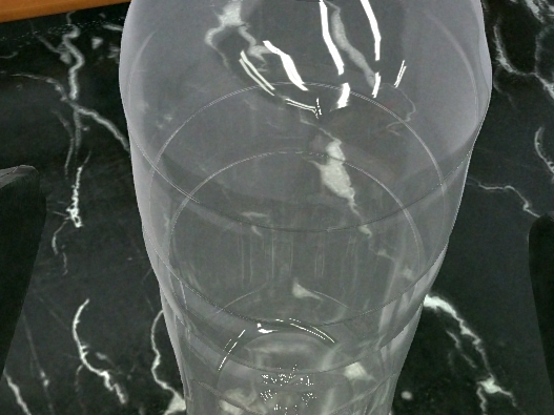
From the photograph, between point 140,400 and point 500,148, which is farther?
point 500,148

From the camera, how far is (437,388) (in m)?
0.266

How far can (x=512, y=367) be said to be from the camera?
27.0 cm

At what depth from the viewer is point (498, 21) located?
358mm

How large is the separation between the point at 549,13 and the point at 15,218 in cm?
29.7

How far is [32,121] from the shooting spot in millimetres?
324

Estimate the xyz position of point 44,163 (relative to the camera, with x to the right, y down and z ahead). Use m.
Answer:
(-0.091, -0.017, 0.313)

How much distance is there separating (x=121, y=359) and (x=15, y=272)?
14.1cm

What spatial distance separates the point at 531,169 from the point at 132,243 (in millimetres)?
158

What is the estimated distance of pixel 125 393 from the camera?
264mm

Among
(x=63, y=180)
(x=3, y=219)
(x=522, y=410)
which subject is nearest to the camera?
(x=3, y=219)

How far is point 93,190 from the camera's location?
30.6 cm

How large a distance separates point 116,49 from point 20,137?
0.190 ft

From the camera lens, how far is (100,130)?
32.2 cm

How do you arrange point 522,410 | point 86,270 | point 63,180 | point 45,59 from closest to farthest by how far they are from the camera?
point 522,410, point 86,270, point 63,180, point 45,59

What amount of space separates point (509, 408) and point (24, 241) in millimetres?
183

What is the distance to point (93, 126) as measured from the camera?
323 mm

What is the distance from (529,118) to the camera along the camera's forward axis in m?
0.328

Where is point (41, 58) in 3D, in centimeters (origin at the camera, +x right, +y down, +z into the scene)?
(-10.1, -6.4, 34.2)

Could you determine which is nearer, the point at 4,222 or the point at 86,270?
the point at 4,222

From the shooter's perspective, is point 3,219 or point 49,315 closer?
point 3,219

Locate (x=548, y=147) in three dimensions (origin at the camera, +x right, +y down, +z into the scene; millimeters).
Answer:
(109, -24, 320)

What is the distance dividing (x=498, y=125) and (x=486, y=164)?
0.021 meters
